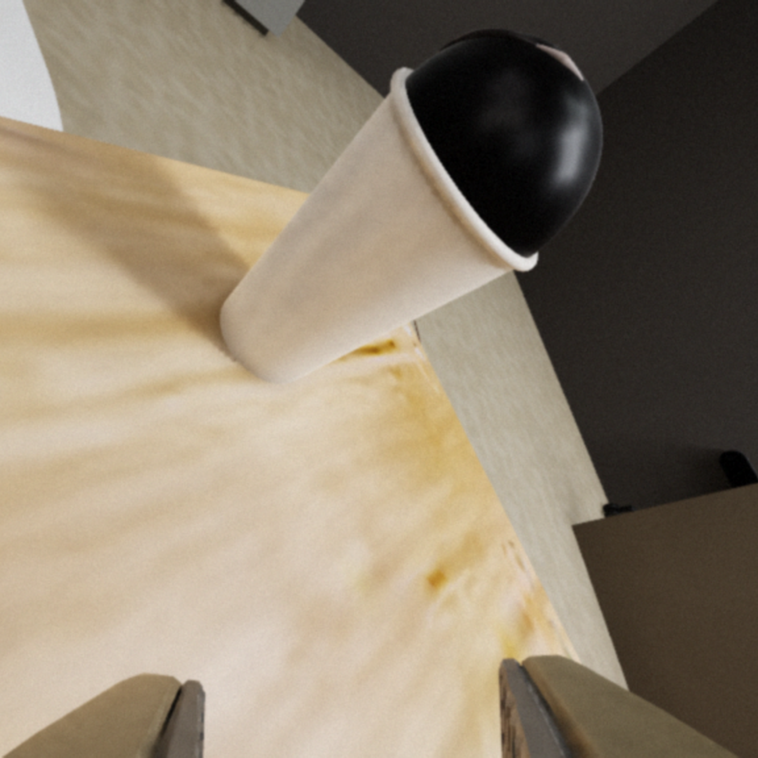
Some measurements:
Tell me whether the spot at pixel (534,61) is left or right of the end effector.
Right.
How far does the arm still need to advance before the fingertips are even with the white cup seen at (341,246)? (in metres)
0.068 m.
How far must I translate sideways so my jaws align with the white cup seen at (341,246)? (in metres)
0.001 m to the left.
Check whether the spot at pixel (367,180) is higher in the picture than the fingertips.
Yes.
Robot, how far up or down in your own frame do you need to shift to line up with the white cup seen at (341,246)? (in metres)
0.132 m up.
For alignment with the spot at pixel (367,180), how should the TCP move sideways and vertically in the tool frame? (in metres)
0.009 m to the right, 0.151 m up.
